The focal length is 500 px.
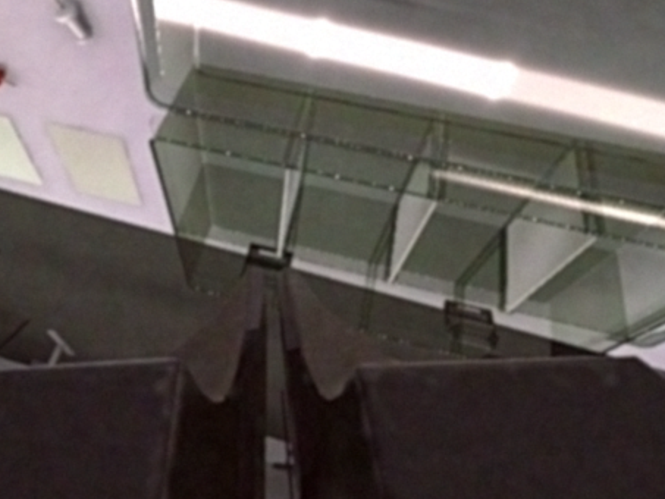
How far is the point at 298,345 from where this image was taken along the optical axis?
0.291 ft

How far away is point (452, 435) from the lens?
3.2 cm

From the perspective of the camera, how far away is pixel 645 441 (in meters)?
0.03

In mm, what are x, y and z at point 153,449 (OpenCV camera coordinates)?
(-11, 11, 29)

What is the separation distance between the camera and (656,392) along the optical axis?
0.112ft

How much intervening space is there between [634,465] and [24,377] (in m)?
0.04

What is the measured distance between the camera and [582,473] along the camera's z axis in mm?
31

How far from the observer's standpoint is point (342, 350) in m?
0.09

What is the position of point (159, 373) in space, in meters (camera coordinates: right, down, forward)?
(-0.011, 0.008, 0.031)

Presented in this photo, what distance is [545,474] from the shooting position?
3.1 cm

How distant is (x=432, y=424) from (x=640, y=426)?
0.01m

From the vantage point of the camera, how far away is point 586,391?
0.111 feet

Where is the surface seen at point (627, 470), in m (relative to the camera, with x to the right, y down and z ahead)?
(0.016, 0.012, 0.031)

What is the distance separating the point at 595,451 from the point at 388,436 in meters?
0.01

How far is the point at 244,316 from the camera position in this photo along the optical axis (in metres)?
0.10

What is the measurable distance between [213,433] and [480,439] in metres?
0.03

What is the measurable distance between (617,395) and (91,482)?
3.1cm
